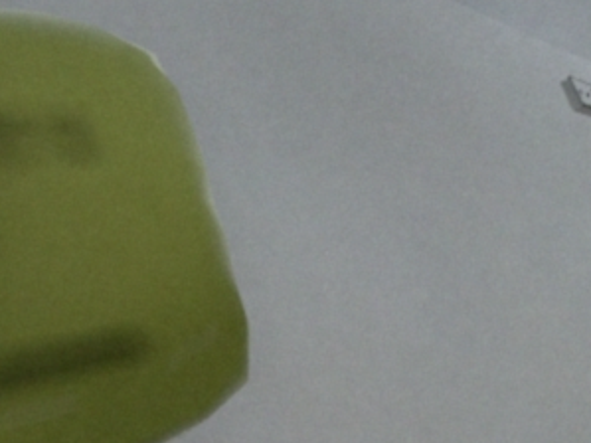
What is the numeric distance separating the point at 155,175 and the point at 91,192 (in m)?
0.015

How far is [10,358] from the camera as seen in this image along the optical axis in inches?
3.74

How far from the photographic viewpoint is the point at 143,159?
4.94 inches

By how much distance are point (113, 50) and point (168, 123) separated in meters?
0.021

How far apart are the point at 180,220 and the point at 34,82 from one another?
0.039 meters

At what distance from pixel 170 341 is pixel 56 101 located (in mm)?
55

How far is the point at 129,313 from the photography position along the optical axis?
0.354 feet

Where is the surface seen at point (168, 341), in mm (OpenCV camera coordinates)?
(-24, 25, 110)

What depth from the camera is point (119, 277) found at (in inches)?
4.34

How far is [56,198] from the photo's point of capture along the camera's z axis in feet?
0.366

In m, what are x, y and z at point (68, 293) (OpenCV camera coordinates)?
(-0.040, 0.014, 0.104)

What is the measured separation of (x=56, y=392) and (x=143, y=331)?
0.060ft

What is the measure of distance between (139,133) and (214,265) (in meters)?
0.035

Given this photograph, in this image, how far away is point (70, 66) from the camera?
12.7 centimetres

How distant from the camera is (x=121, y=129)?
0.126 metres

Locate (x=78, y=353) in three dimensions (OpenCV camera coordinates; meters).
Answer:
(-0.038, 0.024, 0.100)

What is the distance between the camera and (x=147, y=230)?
0.117 meters

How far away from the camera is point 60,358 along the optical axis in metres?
0.098
